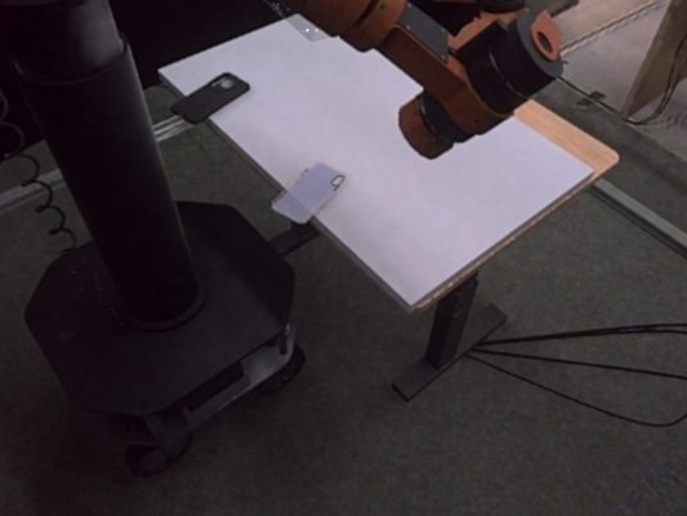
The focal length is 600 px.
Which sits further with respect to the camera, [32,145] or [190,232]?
[32,145]

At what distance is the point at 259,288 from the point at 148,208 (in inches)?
14.27

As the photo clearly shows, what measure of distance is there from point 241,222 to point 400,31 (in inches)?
40.12

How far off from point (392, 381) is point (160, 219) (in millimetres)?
800

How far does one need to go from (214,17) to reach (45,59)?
66.76 inches

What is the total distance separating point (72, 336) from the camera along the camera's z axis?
4.035 ft

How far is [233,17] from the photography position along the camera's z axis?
2.362 meters

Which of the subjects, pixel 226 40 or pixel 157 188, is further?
pixel 226 40

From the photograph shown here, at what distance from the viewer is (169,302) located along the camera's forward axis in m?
1.205

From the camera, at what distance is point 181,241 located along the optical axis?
45.15 inches

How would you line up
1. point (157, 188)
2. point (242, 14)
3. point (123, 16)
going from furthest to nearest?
point (242, 14)
point (123, 16)
point (157, 188)

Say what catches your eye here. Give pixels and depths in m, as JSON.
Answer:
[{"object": "black phone case", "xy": [190, 109], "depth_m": 1.241}, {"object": "translucent lavender phone case", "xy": [309, 181], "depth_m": 1.128}]

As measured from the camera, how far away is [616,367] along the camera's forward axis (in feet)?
5.390

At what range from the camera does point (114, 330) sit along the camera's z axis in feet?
4.074

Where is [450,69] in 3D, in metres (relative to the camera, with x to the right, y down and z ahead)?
(0.085, -0.150, 0.477)

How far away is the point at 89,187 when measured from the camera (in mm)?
942

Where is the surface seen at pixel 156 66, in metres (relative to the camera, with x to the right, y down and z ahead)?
(-0.724, -0.742, 2.361)

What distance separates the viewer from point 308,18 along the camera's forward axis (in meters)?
0.442
